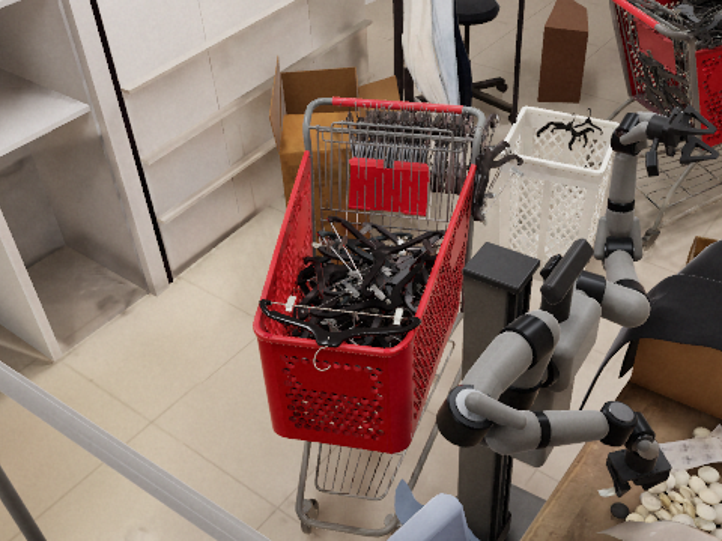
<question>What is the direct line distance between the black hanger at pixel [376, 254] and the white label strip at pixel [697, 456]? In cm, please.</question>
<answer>100 centimeters</answer>
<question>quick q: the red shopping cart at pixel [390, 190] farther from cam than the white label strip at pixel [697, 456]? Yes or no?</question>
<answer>yes</answer>
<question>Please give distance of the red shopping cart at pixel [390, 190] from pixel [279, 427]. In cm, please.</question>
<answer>82 centimeters</answer>
